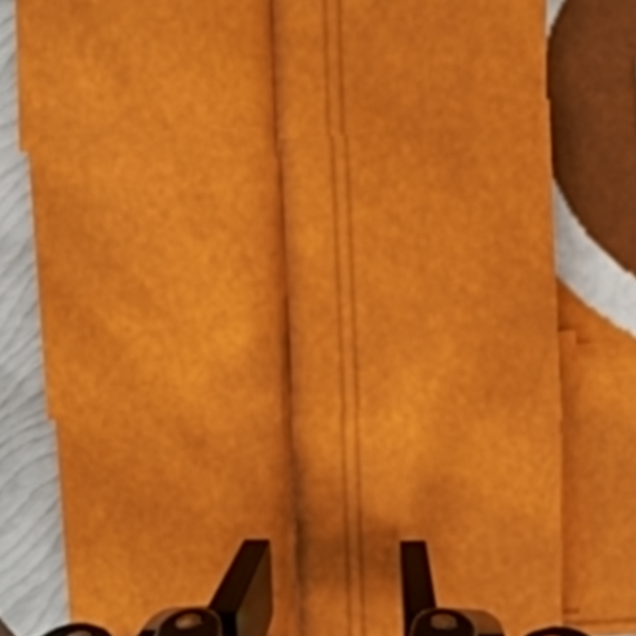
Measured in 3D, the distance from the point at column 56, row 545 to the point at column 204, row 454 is 2.4 inches.
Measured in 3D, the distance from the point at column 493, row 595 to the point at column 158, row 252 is 5.3 inches.
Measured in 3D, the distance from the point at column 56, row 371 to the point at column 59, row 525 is 2.0 inches.
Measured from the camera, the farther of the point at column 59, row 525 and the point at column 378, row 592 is the point at column 59, row 525.
